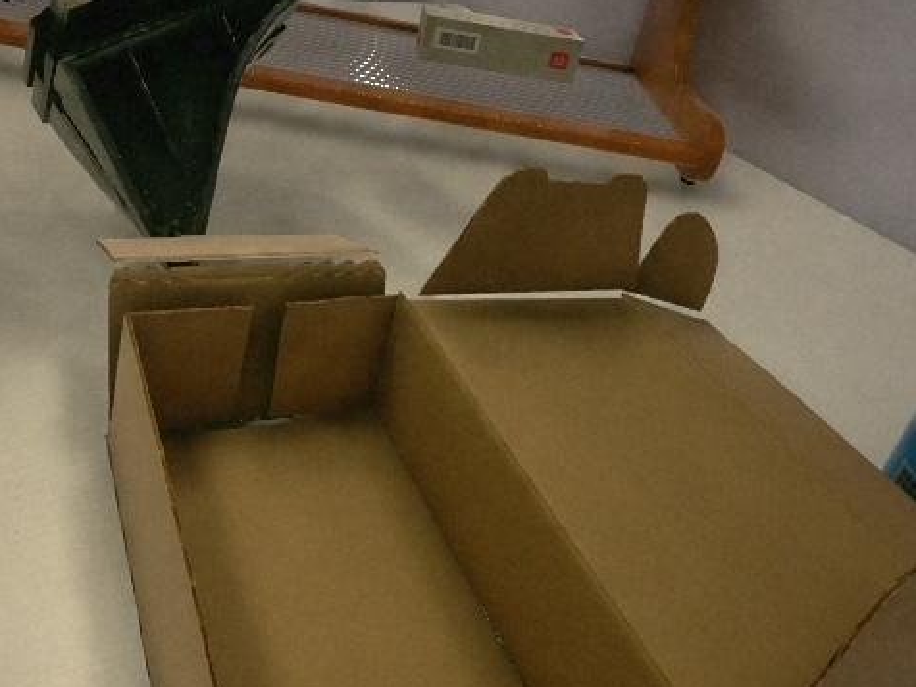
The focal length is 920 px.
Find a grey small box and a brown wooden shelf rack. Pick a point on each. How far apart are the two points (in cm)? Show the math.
Grey small box: pixel (512, 54), depth ≈ 62.5 cm
Brown wooden shelf rack: pixel (403, 83), depth ≈ 57.0 cm
Offset in the image plane ≈ 7.9 cm
Depth offset = 62.5 - 57.0 = 5.5 cm
Total distance = √(offset in the image plane² + depth offset²) = √(7.9² + 5.5²) = 9.6 cm
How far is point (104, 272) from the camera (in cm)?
36.9
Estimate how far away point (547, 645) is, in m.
0.229
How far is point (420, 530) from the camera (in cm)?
28.1
